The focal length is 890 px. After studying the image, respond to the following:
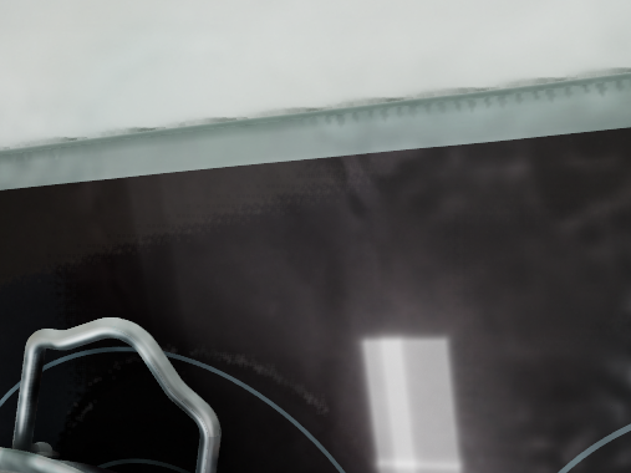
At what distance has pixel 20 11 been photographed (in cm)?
17.3

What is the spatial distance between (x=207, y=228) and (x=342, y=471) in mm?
49

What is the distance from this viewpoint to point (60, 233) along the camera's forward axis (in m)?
0.17

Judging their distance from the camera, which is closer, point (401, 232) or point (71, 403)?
point (401, 232)

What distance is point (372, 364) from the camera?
0.15 metres

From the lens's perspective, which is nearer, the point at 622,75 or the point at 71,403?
the point at 622,75

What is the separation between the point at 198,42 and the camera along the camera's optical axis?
15.8 centimetres

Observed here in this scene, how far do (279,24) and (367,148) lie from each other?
0.087 feet

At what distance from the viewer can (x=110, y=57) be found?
166mm

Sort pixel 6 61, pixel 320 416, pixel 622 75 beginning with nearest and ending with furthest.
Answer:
1. pixel 622 75
2. pixel 320 416
3. pixel 6 61

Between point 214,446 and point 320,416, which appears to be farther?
point 320,416

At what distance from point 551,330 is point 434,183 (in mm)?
29

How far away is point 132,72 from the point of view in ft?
0.54

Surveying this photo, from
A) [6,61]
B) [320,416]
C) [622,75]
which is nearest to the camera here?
[622,75]

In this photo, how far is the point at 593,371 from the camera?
13.4cm

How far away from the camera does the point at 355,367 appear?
15.1cm

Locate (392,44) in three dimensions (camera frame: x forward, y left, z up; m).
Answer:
(0.143, -0.012, 0.030)

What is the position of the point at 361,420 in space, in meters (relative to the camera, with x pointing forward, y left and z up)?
(0.152, -0.008, -0.032)

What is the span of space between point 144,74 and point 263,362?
0.06m

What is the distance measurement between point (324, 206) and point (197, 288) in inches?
1.18

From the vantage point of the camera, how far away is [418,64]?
0.14 meters

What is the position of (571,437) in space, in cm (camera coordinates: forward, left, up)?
(13.7, -4.0, -3.1)
